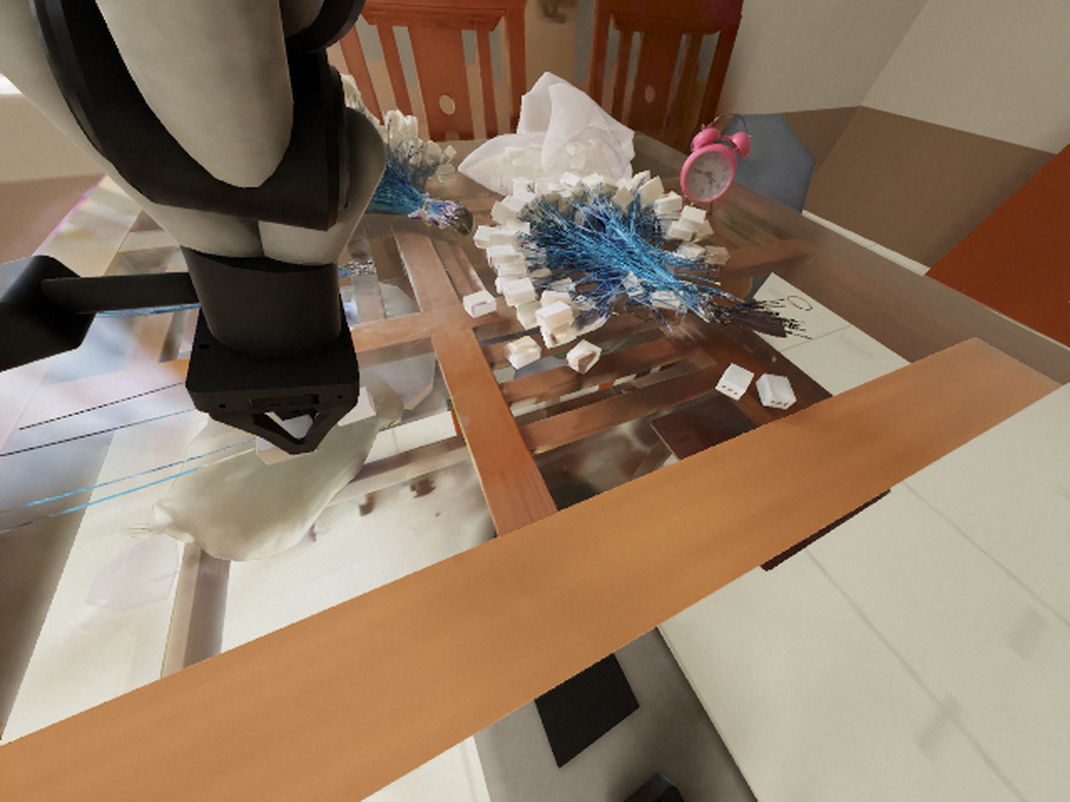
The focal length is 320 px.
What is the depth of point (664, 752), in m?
0.650
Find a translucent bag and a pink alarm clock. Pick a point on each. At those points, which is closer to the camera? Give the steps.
Translucent bag: pixel (550, 131), depth ≈ 51.4 cm
Pink alarm clock: pixel (708, 186), depth ≈ 59.4 cm
Depths: 51.4 < 59.4
Closer to the camera: translucent bag
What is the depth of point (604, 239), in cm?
46.0
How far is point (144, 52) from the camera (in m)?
0.062
